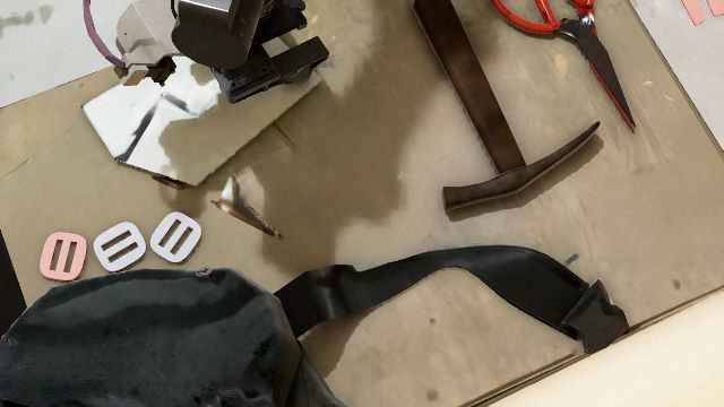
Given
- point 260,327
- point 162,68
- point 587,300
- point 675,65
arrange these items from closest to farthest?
1. point 260,327
2. point 162,68
3. point 587,300
4. point 675,65

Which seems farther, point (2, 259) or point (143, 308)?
point (2, 259)

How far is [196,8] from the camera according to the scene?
0.590 m

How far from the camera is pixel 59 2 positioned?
1.580m

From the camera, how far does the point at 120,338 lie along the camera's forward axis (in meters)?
0.625

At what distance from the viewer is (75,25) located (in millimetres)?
1567

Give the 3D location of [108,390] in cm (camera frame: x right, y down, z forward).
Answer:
(-18.6, 13.7, 62.7)

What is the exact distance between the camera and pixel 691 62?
85.1 centimetres

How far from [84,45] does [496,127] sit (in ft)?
3.282

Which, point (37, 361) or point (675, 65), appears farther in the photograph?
point (675, 65)

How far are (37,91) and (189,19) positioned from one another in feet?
3.408

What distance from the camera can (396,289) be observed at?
77.9 cm

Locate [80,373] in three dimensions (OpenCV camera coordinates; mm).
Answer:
(-206, 125, 628)

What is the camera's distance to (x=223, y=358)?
0.625 metres

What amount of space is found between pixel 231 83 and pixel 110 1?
963mm

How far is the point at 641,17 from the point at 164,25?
47.4 cm

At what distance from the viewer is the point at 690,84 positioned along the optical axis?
0.844 m
